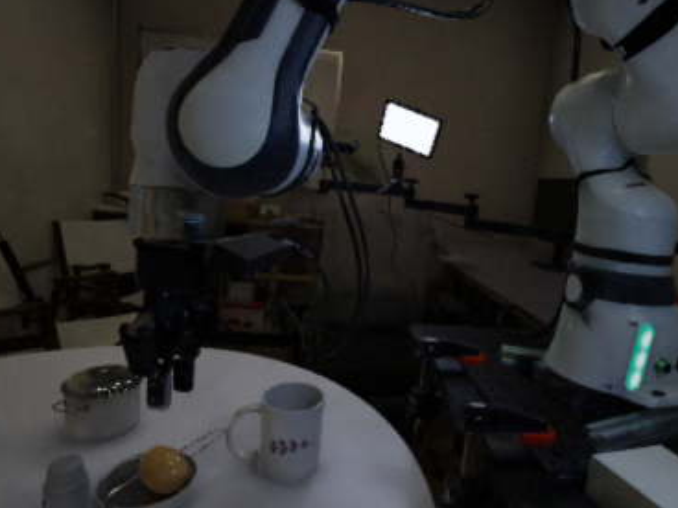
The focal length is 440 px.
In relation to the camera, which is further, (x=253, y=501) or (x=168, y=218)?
(x=253, y=501)

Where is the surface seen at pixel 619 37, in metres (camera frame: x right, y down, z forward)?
(0.294, -0.225, 0.423)

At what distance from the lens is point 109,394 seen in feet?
2.061

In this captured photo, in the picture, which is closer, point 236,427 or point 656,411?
point 656,411

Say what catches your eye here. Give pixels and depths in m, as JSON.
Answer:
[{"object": "small steel pan", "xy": [116, 483], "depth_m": 0.552}, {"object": "salt shaker", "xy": [70, 486], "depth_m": 0.474}, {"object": "metal cookware", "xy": [115, 376], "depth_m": 0.657}, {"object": "tall steel pot", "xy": [120, 418], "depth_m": 0.643}, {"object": "white mug", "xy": [277, 459], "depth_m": 0.556}]

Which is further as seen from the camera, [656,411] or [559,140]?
[559,140]

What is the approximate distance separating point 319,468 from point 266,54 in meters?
0.506

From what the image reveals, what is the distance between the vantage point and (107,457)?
1.993 ft

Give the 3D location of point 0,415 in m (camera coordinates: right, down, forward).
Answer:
(-0.476, 0.231, 0.698)

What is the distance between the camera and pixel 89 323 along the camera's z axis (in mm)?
2042

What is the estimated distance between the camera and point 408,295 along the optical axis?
1885mm

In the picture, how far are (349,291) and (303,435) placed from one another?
4.400ft

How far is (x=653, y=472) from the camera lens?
1.164 feet

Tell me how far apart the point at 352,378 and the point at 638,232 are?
1199 millimetres

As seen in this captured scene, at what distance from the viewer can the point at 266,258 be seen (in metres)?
0.447

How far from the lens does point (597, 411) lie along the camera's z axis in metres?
0.514

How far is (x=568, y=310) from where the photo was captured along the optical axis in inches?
20.70

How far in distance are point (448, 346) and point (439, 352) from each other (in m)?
0.016
